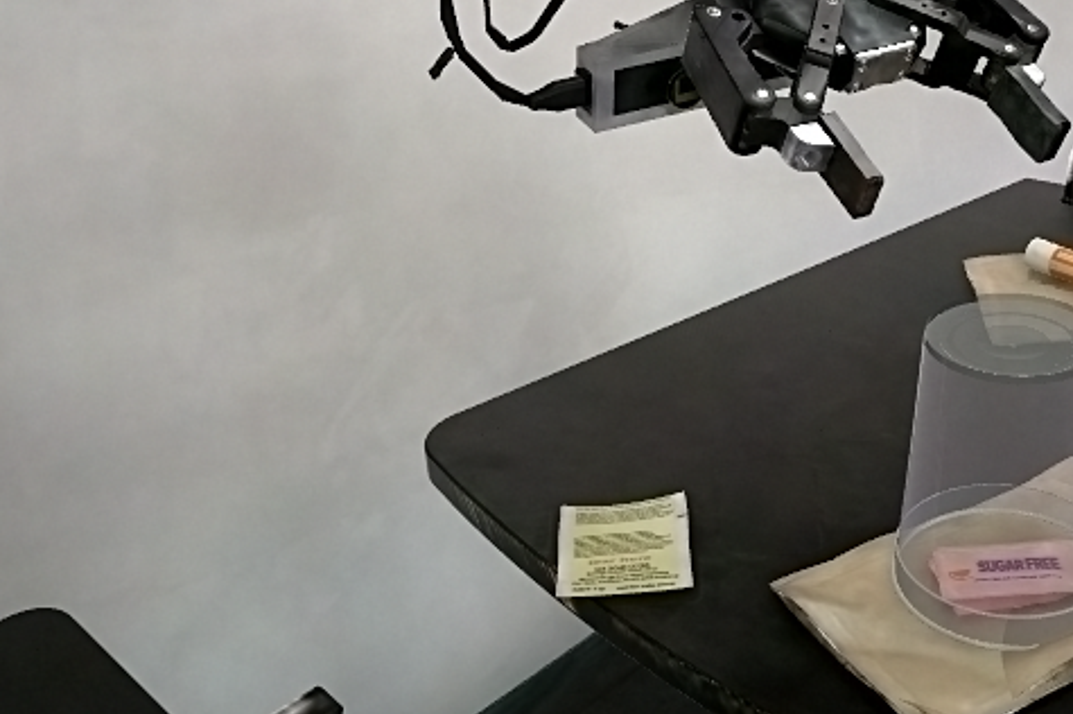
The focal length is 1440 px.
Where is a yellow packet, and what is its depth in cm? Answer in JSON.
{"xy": [599, 568], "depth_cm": 60.6}
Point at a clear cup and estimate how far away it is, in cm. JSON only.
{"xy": [1019, 572], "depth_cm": 53.7}
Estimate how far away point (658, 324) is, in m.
1.84
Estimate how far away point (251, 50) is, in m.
1.31
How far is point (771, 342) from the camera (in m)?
0.79
